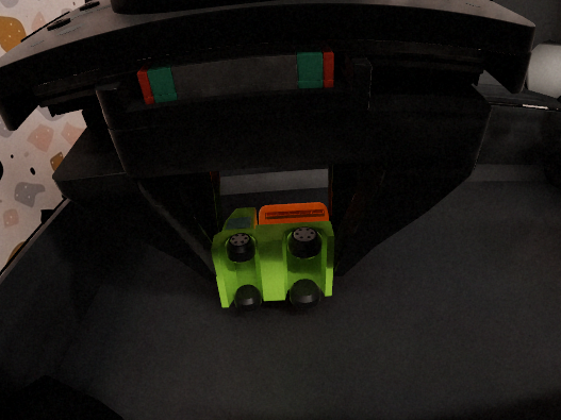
Taking depth into account, the spot at pixel (302, 409) and the spot at pixel (285, 248) are 2.1 inches apart.
Looking at the spot at pixel (139, 195) and the spot at pixel (37, 304), the one further back is the spot at pixel (37, 304).
The depth of the spot at pixel (491, 202) is 8.1 inches.
The distance from the camera to the spot at pixel (5, 208) is 10.1 inches.
Taking depth into account, the spot at pixel (37, 304) and the spot at pixel (5, 208) are 8.8 inches apart.
